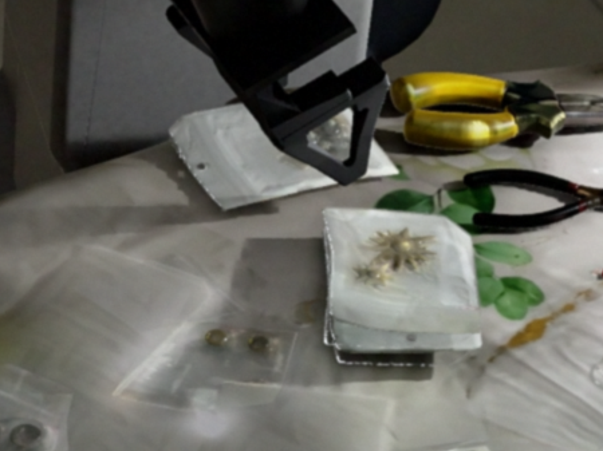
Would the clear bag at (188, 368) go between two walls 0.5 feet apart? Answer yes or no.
Yes.
